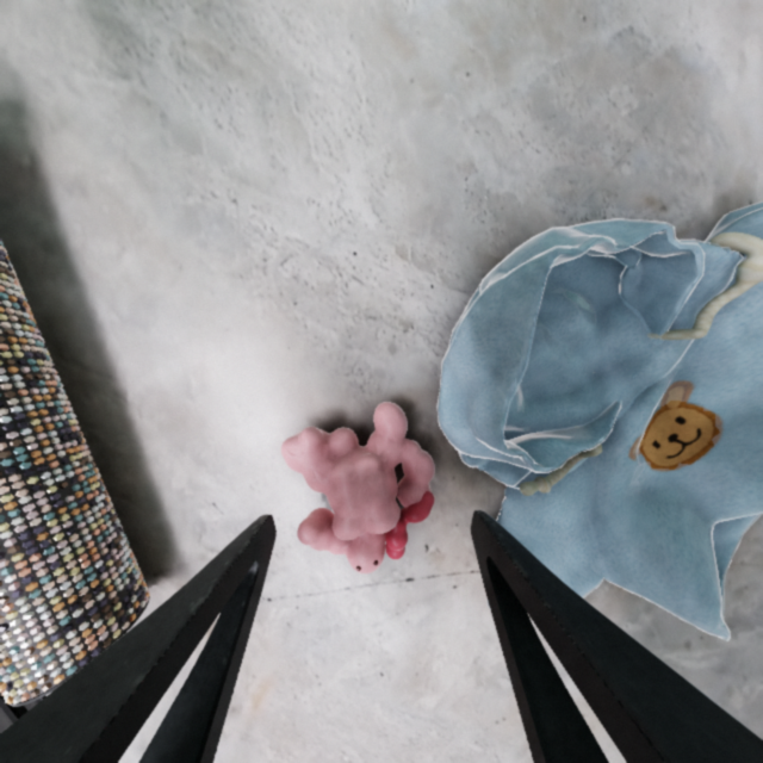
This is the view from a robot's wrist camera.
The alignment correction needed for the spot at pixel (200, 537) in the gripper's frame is 8.8 centimeters left and 3.6 centimeters down.
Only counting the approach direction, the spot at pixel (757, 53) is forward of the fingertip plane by 9.5 centimeters.
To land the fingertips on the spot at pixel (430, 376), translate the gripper 2.9 centimeters right, 4.1 centimeters up and 4.6 centimeters forward.
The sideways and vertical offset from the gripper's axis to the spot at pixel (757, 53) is 18.2 centimeters right and 18.3 centimeters up.
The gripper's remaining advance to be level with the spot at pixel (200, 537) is 1.9 centimeters.
